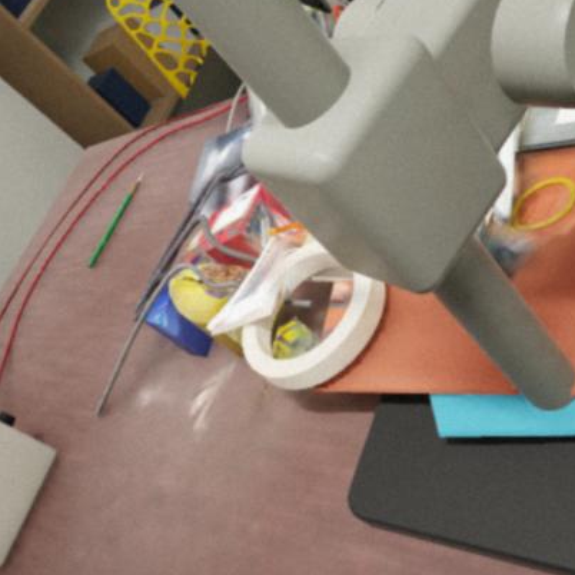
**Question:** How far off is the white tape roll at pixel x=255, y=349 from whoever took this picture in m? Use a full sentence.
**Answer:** Along the camera's viewing axis, the white tape roll at pixel x=255, y=349 is 0.457 m out.

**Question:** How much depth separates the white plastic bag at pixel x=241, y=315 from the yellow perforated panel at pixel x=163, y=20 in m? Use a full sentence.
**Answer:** The yellow perforated panel at pixel x=163, y=20 is more remote from the camera than the white plastic bag at pixel x=241, y=315 by 1.013 m.

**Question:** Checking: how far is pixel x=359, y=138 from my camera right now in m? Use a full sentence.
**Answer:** Pixel x=359, y=138 sits 0.210 m from the camera.

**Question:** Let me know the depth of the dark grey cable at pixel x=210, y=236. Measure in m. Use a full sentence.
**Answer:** The distance between the lens and the dark grey cable at pixel x=210, y=236 is 0.577 m.

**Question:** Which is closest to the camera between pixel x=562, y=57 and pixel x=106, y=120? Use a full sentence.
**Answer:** Of pixel x=562, y=57 and pixel x=106, y=120, the shallower in depth is pixel x=562, y=57.

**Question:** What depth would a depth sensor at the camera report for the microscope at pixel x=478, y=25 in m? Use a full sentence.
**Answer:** The microscope at pixel x=478, y=25 has a depth from the camera of 0.231 m.

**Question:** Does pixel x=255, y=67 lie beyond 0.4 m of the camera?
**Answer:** no

